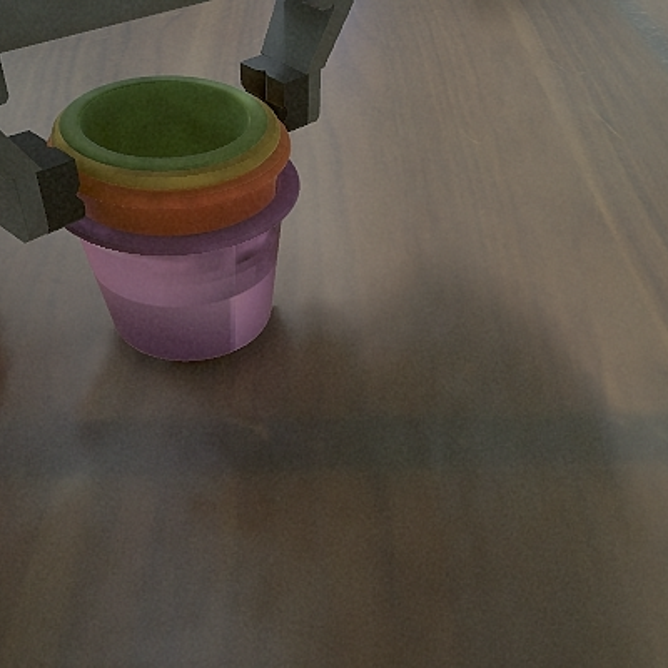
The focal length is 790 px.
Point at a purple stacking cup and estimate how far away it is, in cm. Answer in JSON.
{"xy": [191, 296], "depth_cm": 20.7}
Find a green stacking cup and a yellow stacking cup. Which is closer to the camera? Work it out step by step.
Green stacking cup: pixel (192, 127), depth ≈ 22.3 cm
Yellow stacking cup: pixel (112, 172), depth ≈ 18.2 cm
Comparison: 18.2 < 22.3
Closer: yellow stacking cup
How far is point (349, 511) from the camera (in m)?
0.194
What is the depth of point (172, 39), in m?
0.394
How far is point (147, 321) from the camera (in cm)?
21.4
